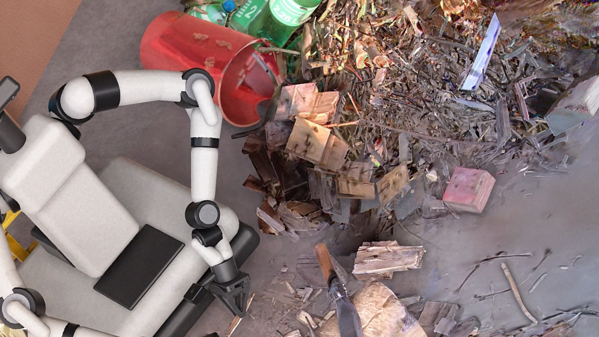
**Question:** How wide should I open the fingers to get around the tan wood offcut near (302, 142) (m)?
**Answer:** Approx. 0.09 metres.

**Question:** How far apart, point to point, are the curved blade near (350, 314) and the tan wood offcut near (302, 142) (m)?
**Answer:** Approx. 0.51 metres.

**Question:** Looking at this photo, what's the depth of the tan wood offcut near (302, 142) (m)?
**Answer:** Approx. 4.25 metres.

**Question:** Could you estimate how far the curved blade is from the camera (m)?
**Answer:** Approx. 3.92 metres.

